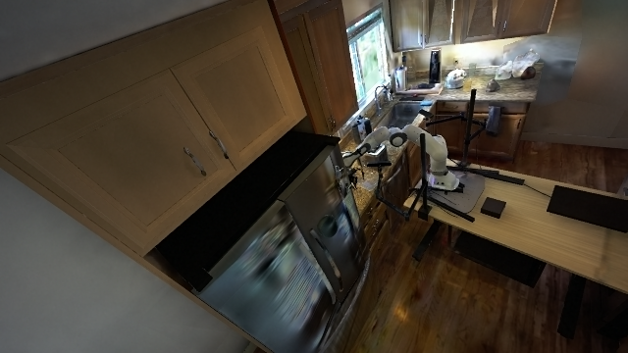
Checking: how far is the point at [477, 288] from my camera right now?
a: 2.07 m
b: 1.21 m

a

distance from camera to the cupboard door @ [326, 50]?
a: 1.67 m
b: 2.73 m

a

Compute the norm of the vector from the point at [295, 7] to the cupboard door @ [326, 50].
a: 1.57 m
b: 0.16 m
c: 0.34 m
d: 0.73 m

c

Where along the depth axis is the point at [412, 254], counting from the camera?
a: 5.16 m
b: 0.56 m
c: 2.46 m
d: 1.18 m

c

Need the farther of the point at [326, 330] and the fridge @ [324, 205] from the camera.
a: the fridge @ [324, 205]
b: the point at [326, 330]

b

